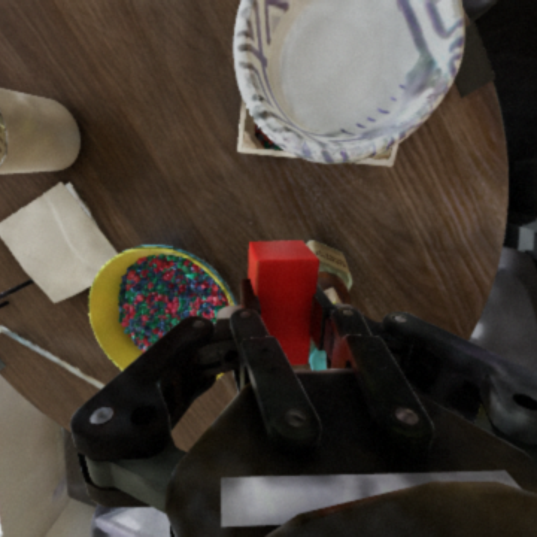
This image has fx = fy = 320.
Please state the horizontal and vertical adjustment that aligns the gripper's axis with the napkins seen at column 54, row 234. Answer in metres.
left 0.245m / down 0.034m
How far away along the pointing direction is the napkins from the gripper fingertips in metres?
about 0.251m
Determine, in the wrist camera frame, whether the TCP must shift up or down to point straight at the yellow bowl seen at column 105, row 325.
down
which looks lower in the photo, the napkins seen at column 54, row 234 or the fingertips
the fingertips
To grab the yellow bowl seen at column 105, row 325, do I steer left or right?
left
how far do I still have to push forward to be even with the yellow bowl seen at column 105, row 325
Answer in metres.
about 0.178m
